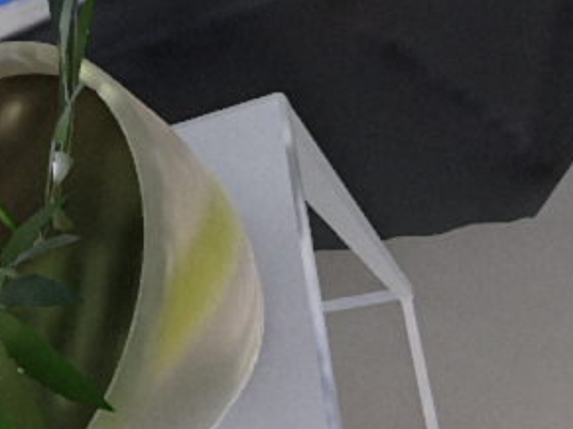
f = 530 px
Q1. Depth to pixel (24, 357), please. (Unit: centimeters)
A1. About 7.6 centimeters.

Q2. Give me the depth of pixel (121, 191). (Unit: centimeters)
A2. Somewhere near 17.3 centimeters.

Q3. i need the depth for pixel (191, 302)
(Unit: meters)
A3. Looks like 0.161 meters.

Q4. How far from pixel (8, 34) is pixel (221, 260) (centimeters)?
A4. About 40.7 centimeters.

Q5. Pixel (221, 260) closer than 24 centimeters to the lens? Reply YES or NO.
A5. YES.

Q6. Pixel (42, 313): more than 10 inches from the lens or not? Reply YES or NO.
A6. NO.

